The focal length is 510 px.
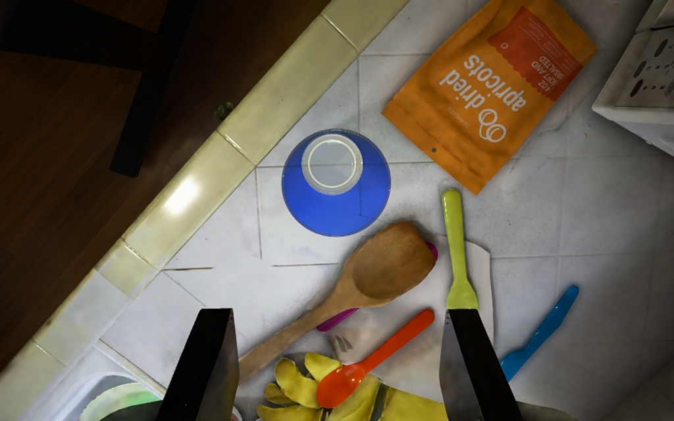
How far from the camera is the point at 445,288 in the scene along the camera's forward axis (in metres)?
0.572

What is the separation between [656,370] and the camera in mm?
607

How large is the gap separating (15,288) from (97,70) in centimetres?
67.9

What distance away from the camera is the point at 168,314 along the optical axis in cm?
56.8

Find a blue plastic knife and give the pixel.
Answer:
(515,358)

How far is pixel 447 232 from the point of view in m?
0.550

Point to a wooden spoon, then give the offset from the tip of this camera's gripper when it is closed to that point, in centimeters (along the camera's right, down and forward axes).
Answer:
[393,245], offset (5.9, 0.8, 42.2)

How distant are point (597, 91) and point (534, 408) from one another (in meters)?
0.524

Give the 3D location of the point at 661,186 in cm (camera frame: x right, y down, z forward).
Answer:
(35.2, -2.6, 55.8)

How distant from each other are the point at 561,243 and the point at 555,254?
0.014 metres

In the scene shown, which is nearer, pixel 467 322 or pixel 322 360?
pixel 467 322

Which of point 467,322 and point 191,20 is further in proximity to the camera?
point 191,20

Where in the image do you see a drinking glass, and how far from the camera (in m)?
(320, 177), 0.531 m

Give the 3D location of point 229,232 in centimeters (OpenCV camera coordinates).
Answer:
(-11.5, 2.4, 55.0)

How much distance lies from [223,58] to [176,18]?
17.2 centimetres

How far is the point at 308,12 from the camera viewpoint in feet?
4.454

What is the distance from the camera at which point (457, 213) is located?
0.546 m

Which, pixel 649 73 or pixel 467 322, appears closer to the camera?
pixel 467 322

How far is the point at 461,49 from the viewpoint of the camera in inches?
19.65

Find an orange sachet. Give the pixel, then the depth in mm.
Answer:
(512, 57), 483 mm

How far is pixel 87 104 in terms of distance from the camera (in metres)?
1.387
